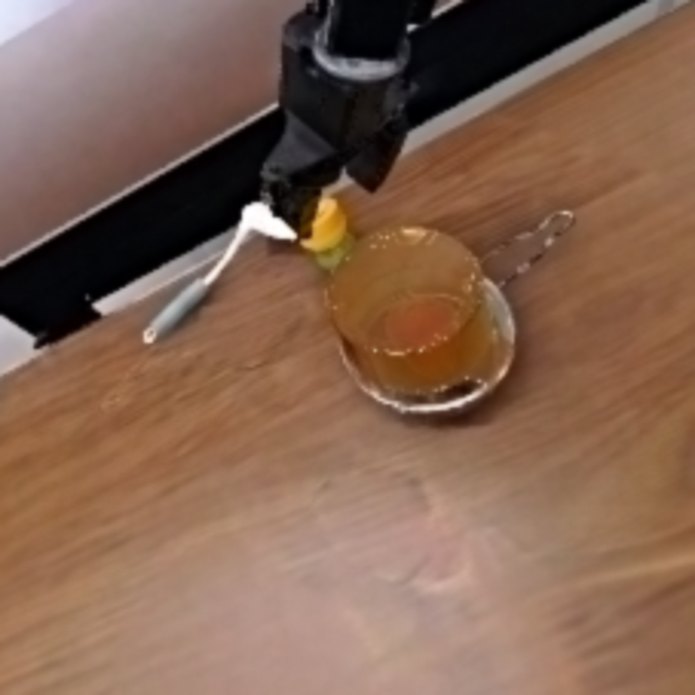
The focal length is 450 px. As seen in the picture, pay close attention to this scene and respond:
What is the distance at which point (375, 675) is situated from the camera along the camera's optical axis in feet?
0.811

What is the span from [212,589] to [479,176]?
0.322m

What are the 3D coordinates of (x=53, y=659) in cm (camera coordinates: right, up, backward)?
(-17.6, -16.6, -27.4)

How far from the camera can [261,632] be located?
0.857 ft

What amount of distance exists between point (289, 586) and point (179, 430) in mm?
117

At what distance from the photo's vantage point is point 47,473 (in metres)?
0.325

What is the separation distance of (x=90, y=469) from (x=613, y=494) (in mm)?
307

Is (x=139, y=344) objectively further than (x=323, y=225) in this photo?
Yes

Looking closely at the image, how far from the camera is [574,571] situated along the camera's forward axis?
0.249 metres

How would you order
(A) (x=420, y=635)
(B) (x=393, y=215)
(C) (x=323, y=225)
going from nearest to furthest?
(A) (x=420, y=635), (C) (x=323, y=225), (B) (x=393, y=215)

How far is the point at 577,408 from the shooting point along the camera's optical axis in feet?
0.899

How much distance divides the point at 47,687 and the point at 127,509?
0.090 meters

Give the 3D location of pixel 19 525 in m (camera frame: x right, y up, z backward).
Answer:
(-0.240, -0.117, -0.313)

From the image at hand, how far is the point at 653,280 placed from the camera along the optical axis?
292mm

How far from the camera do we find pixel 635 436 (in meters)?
0.265

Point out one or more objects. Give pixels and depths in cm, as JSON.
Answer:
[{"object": "white ladle", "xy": [258, 215], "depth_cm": 34.2}, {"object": "amber bowl", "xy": [420, 326], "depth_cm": 23.0}]

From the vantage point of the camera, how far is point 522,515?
0.260m
